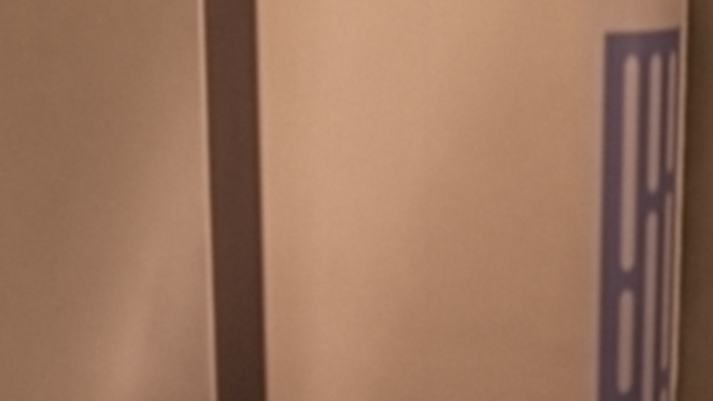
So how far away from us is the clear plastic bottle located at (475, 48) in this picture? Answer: 141 mm from the camera.
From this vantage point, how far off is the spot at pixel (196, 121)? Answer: About 209 mm.
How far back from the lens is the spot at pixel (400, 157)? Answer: It's roughly 144 mm from the lens.
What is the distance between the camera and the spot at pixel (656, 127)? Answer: I'd estimate 144 mm.
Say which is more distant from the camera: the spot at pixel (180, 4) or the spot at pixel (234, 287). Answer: The spot at pixel (180, 4) is the more distant one.
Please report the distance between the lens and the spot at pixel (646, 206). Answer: 145 mm from the camera.
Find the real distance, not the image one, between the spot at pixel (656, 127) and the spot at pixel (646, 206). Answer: roughly 9 mm
